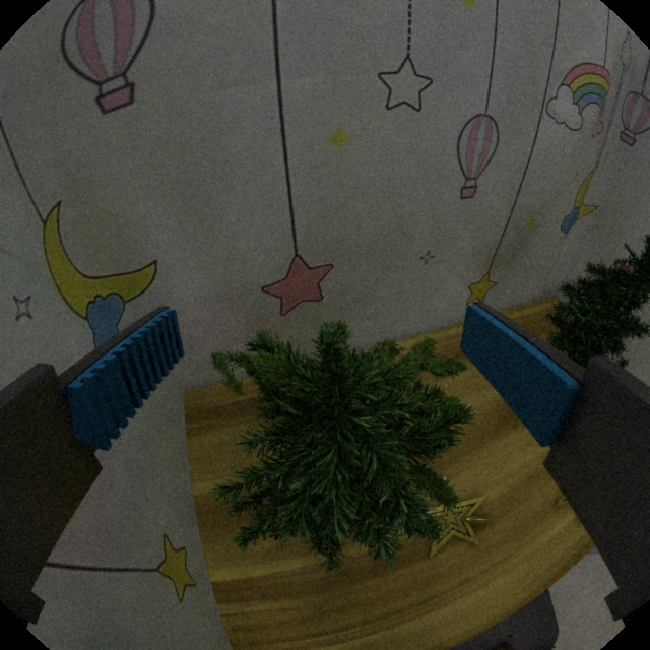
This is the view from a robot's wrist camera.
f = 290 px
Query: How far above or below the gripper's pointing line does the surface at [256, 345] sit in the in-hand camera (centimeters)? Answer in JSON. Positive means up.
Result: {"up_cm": -7.5}
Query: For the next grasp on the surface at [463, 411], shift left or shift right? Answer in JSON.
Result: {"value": "right"}
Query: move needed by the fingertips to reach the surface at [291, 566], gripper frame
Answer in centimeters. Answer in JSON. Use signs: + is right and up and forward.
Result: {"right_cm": -4.8, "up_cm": -43.5, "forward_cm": 10.1}
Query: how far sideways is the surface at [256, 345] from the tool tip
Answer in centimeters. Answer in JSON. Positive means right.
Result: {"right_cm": -5.7}
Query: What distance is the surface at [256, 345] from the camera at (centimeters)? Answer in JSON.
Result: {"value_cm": 25.1}
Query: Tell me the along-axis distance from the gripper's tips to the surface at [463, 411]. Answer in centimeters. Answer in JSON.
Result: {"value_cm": 11.1}
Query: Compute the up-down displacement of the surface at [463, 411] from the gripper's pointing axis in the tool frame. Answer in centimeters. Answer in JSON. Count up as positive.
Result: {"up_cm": -12.8}
